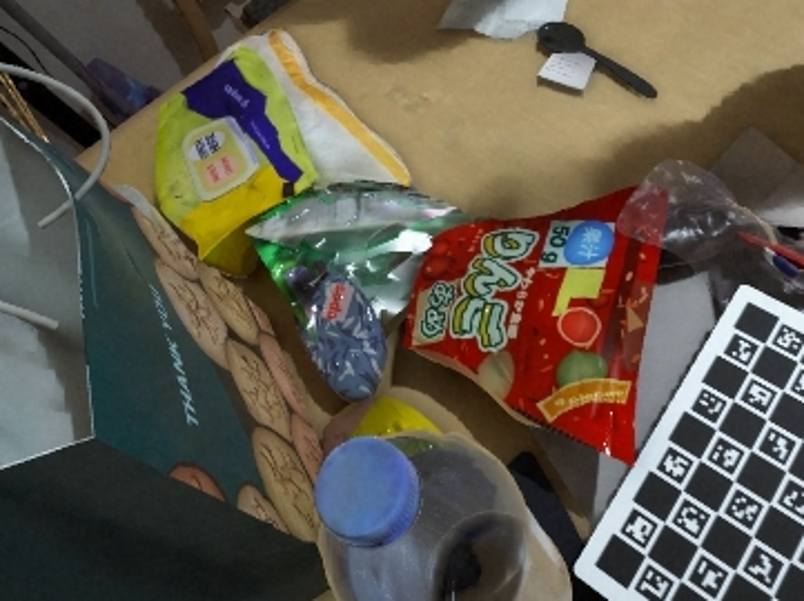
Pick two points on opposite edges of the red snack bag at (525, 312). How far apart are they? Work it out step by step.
True size ≈ 15.8 cm
Edges: (409, 298), (645, 327)
Size in the image = √((645 - 409)² + (327 - 298)²) = 238 px
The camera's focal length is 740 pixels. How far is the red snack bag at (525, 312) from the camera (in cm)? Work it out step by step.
Depth = focal length · true size / size in the image = 740 · 15.8 / 238 = 49.1 cm
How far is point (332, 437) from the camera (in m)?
0.502
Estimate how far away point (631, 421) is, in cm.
41.5
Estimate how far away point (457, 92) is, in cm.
68.2
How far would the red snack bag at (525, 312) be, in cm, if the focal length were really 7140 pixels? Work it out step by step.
Depth = focal length · true size / size in the image = 7140 · 15.8 / 238 = 474.0 cm
